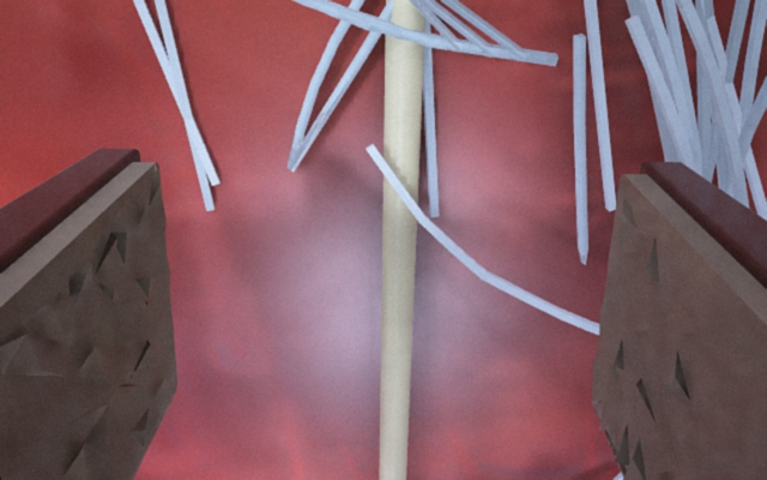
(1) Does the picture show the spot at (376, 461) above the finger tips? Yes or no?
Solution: no
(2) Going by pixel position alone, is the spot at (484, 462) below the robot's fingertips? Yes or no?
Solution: yes
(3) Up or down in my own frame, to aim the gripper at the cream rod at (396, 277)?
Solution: down
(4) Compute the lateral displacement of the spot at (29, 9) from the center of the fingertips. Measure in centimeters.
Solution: 4.7 cm to the left
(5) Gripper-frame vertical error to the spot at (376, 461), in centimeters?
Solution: 6.2 cm down
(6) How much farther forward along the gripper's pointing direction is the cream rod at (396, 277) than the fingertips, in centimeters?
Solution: ~4.3 cm
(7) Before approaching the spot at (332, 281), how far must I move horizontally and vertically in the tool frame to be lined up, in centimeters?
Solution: 0.9 cm to the left and 2.2 cm down
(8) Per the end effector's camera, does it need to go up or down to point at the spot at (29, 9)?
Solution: up
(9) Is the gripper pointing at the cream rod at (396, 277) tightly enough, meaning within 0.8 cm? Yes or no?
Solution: no
